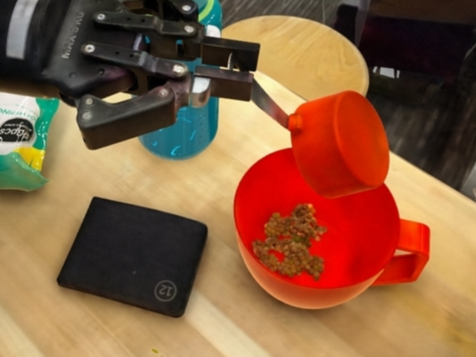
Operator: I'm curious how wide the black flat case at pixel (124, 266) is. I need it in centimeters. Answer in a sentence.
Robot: The width of the black flat case at pixel (124, 266) is 12.0 centimetres.
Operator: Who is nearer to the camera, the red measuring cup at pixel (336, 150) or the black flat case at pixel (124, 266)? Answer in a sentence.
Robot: For the red measuring cup at pixel (336, 150) versus the black flat case at pixel (124, 266), closer to the camera is the red measuring cup.
